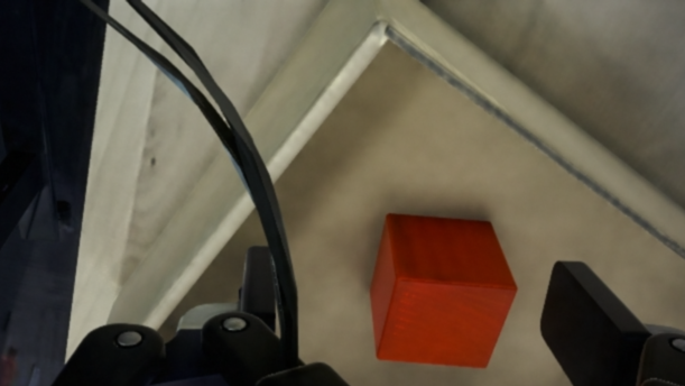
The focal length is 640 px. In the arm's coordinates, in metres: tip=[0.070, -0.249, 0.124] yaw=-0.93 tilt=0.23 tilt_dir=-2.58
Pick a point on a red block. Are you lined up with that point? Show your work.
Red block: at (438, 309)
Going straight down, the gripper lands at: (373, 84)
Gap right in the image ≈ 0.035 m
Gap up in the image ≈ -0.080 m
Image right, in the arm's axes = (cos(yaw), sin(yaw)) = (cos(-0.93), sin(-0.93)) = (0.598, -0.802)
Image up, in the arm's axes = (-sin(yaw), cos(yaw)) = (0.802, 0.598)
Move = gap right × image right + gap up × image up = 0.035 × (0.598, -0.802) + (-0.080) × (0.802, 0.598) = (-0.043, -0.076) m
Target = tip + move = (0.070, -0.249) + (-0.043, -0.076) = (0.027, -0.325) m
Length of the move = √((-0.043)² + (-0.076)²) = 0.087 m
Lined up (within 0.02 m)? 0.087 ≥ 0.02, so no
